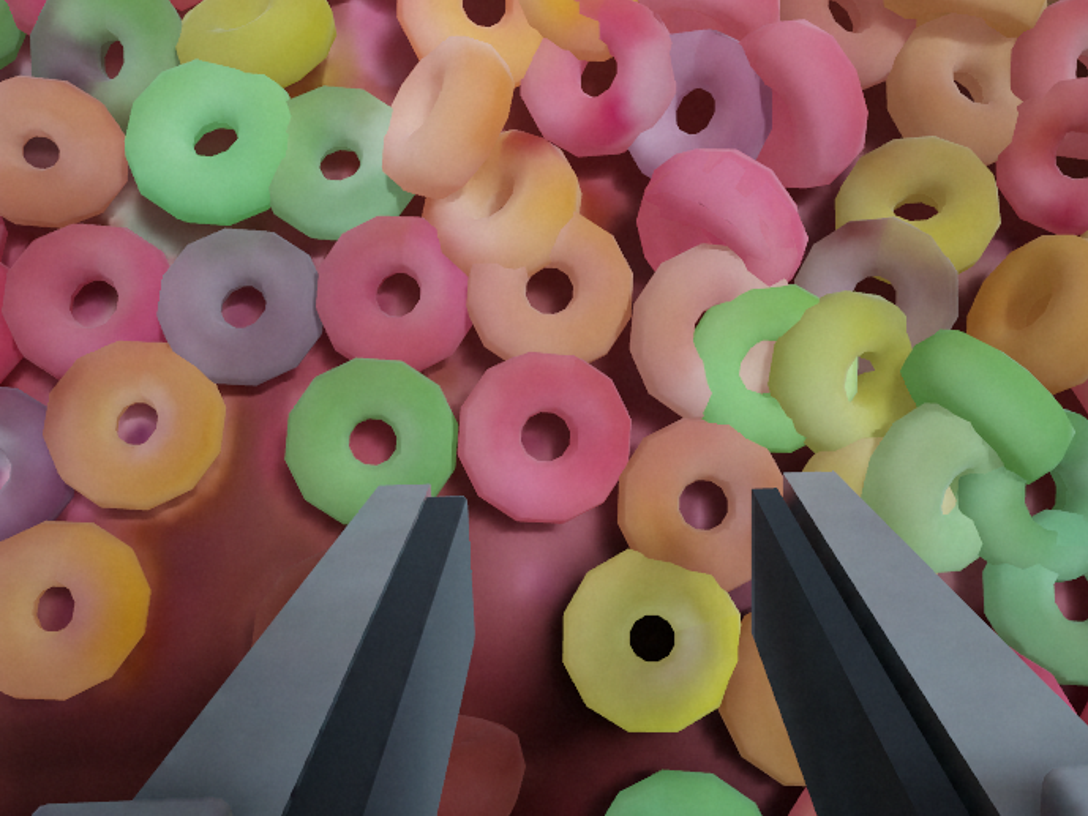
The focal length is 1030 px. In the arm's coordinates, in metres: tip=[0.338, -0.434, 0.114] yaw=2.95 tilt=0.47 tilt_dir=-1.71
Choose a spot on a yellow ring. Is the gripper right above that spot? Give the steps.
Yellow ring: at (667, 695)
Where the gripper would land: (613, 576)
Error right in the image ≈ 0.004 m
Error up in the image ≈ -0.011 m
Image right, in the arm's axes = (cos(yaw), sin(yaw)) = (cos(2.95), sin(2.95)) = (-0.982, 0.190)
Image up, in the arm's axes = (-sin(yaw), cos(yaw)) = (-0.190, -0.982)
Move = error right · image right + error up · image up = 0.004 · (-0.982, 0.190) + (-0.011) · (-0.190, -0.982) = (-0.002, 0.012) m
New position = tip + move = (0.338, -0.434) + (-0.002, 0.012) = (0.336, -0.422) m
Length of the move = √((-0.002)² + 0.012²) = 0.012 m
Lined up (within 0.02 m)? 0.012 < 0.02, so yes
